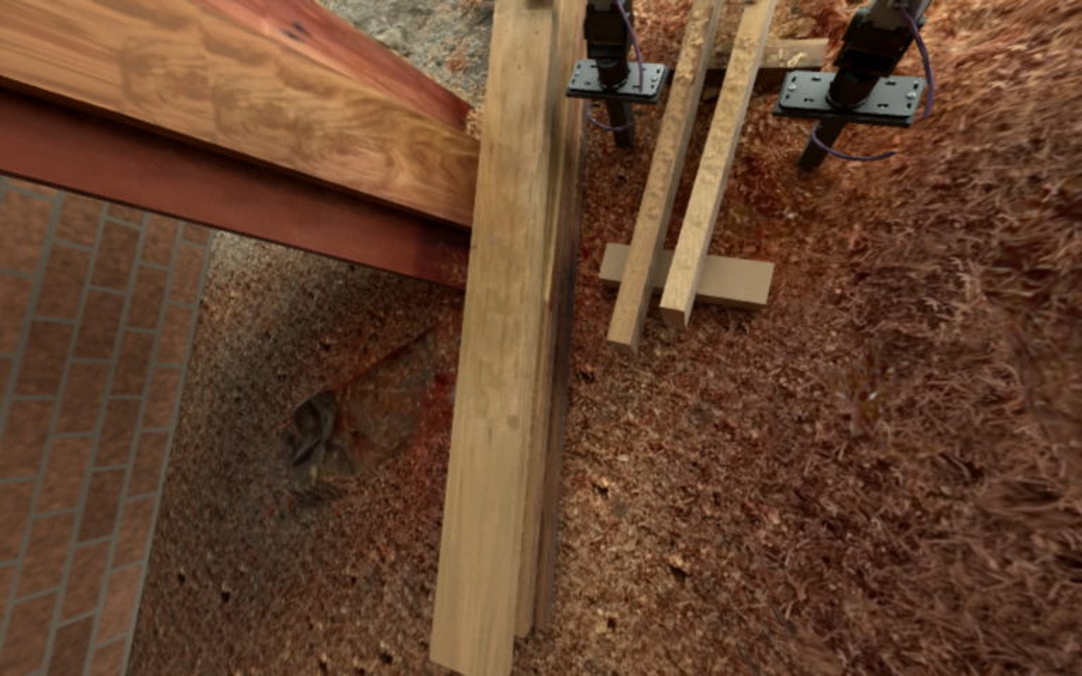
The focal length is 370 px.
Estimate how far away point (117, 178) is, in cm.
62.5
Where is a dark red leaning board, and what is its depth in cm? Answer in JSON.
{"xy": [172, 165], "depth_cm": 67.1}
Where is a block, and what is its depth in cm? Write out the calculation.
Location: (743, 282)
Edge pixels: (730, 306), (738, 259)
Size in the image = √((738 - 730)² + (306 - 259)²) = 48 px
Actual size ≈ 10.7 cm
Depth = focal length × actual size / size in the image = 370 × 10.7 / 48 = 82.5 cm
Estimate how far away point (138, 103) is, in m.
0.61
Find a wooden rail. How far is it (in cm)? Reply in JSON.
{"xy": [645, 272], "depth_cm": 71.5}
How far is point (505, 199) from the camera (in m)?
0.82
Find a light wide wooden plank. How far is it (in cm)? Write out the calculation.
Location: (502, 386)
Edge pixels: (462, 334), (535, 339)
Size in the image = √((535 - 462)² + (339 - 334)²) = 73 px
Actual size ≈ 16.3 cm
Depth = focal length × actual size / size in the image = 370 × 16.3 / 73 = 82.6 cm
